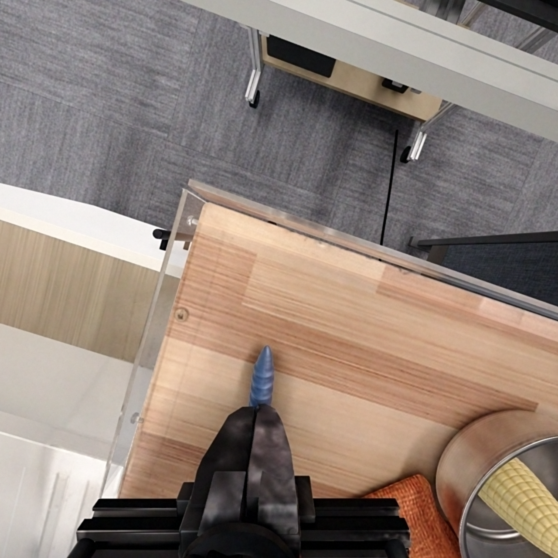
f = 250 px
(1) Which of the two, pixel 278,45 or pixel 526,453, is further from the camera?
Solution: pixel 278,45
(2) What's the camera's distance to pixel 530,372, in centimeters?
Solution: about 14.2 cm
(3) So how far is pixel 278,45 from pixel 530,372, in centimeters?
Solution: about 71.1 cm
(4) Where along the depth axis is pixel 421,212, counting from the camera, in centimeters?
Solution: about 71.9 cm
